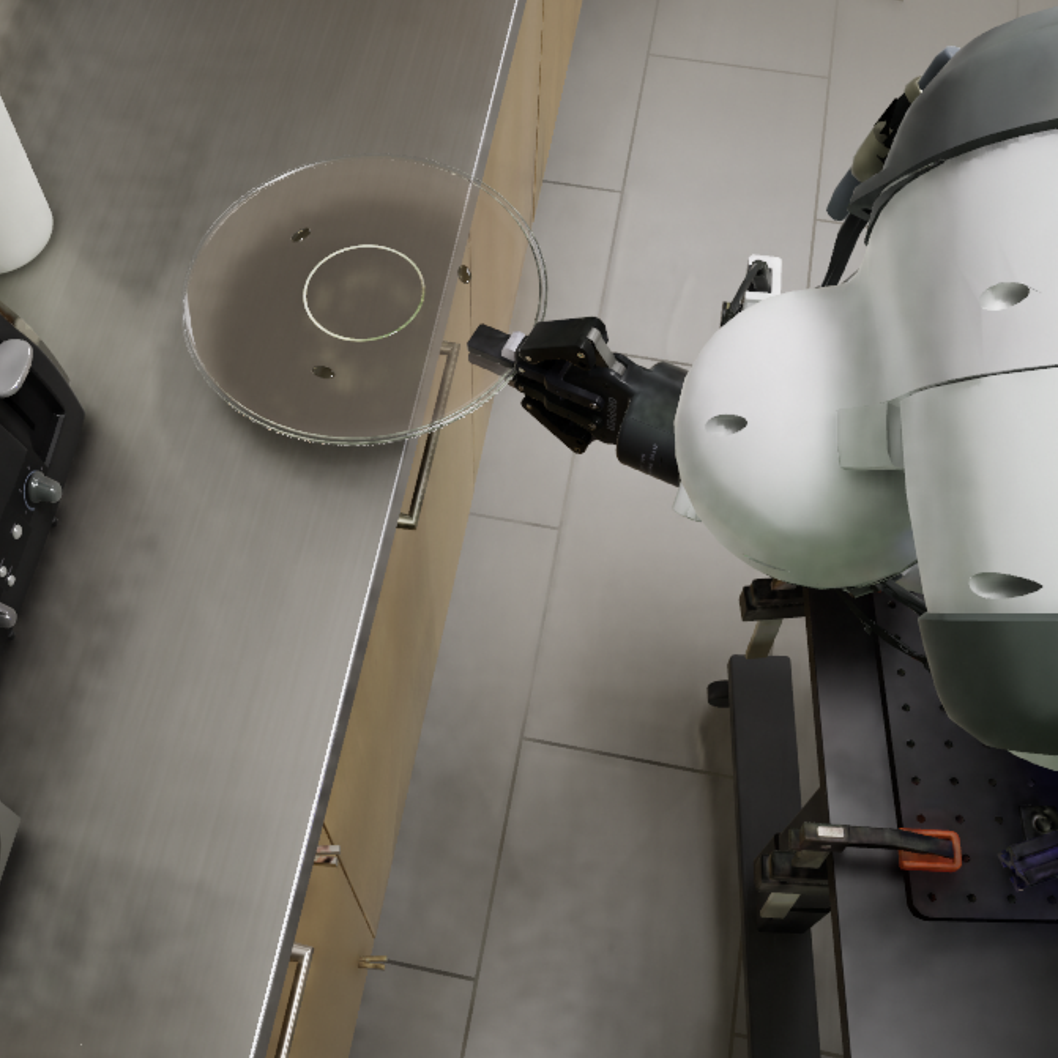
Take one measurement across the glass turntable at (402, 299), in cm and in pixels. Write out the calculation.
True size ~ 26.3 cm
Opposite edges: (181, 299), (546, 299)
Size in pixels = 546 - 181 = 365 px
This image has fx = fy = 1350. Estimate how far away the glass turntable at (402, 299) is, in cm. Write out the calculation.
Depth = focal length * true size / size in pixels = 1350 * 26.3 / 365 = 97.3 cm
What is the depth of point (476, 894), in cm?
164.6
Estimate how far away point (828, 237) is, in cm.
209.2
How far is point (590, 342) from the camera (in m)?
0.871
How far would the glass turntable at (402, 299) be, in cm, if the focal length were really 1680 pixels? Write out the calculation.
Depth = focal length * true size / size in pixels = 1680 * 26.3 / 365 = 121.1 cm
